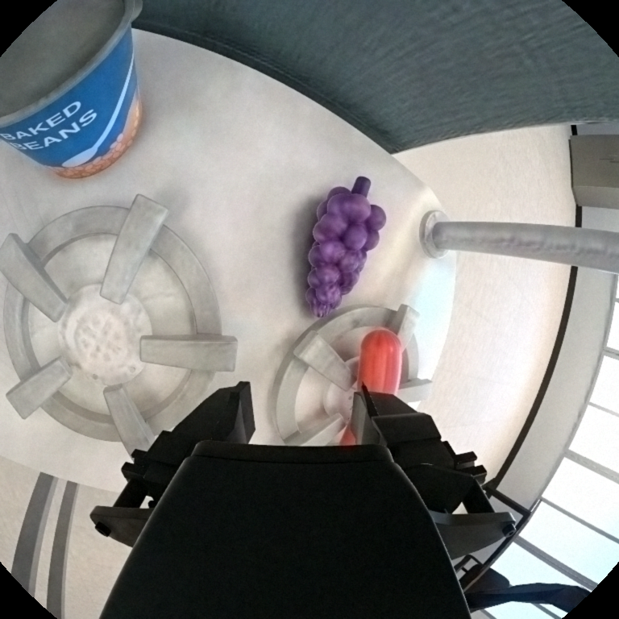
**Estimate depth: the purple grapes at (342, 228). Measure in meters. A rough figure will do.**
The distance between the lens and the purple grapes at (342, 228) is 0.13 m.

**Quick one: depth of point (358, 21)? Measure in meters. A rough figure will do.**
Point (358, 21) is at a depth of 0.10 m.

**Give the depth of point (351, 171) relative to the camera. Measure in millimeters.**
In this image, the depth of point (351, 171) is roughly 164 mm.

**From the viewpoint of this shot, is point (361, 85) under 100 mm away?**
no

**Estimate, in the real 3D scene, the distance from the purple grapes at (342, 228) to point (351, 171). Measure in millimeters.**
The segment joining the purple grapes at (342, 228) and point (351, 171) has a length of 60 mm.

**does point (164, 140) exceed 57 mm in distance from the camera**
yes

